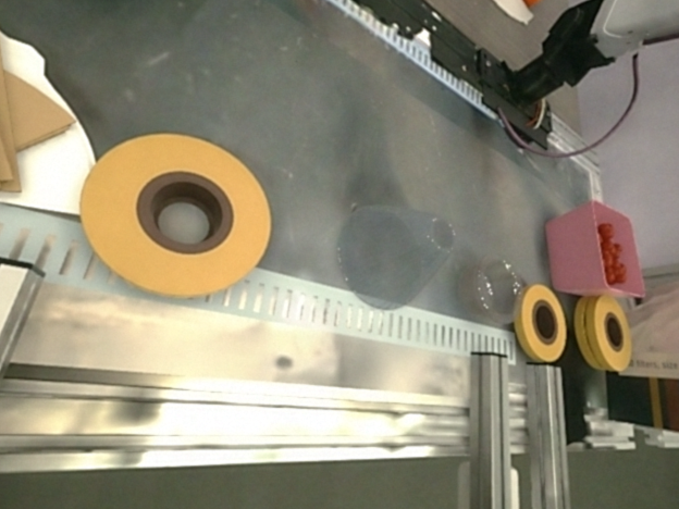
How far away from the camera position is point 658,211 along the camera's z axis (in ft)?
1.946

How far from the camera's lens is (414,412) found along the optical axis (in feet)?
1.106

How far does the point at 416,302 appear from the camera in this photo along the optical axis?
0.358 m

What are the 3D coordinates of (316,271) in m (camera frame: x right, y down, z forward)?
(-0.019, 0.018, 0.309)

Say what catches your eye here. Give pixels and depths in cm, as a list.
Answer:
- pink bin (599,255): 44.3 cm
- yellow ring (120,205): 22.2 cm
- clear cone (368,261): 30.1 cm

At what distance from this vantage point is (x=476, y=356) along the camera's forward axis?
371 mm

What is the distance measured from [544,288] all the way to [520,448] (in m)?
0.210

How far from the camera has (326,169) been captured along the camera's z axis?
0.342m

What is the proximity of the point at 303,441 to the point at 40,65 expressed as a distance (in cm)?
33.6

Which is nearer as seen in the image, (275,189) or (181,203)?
(181,203)

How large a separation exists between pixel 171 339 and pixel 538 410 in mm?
431

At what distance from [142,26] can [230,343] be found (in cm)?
26.5

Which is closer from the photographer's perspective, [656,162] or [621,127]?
[656,162]

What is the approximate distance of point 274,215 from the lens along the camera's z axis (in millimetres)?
302

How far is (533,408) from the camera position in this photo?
1.311ft

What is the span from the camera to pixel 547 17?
749mm

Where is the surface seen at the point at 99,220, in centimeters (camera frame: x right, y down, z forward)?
(-14.5, -2.0, 21.5)
